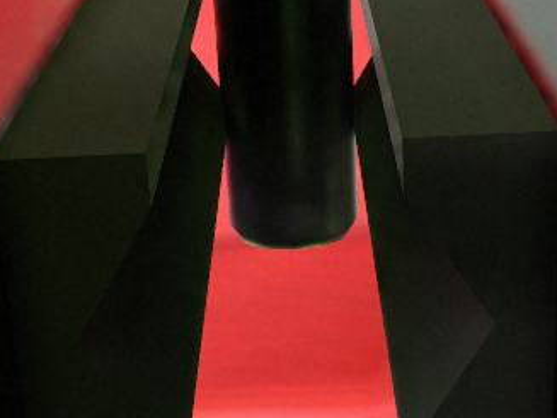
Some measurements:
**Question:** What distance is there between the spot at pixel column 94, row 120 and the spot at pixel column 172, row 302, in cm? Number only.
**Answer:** 1.8

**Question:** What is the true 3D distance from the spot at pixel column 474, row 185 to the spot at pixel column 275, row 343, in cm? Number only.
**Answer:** 16.5

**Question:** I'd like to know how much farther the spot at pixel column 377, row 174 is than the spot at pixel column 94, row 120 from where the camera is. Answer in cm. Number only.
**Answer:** 3.7

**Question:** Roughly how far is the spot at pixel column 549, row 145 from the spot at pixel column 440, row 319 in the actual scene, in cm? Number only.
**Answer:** 1.5

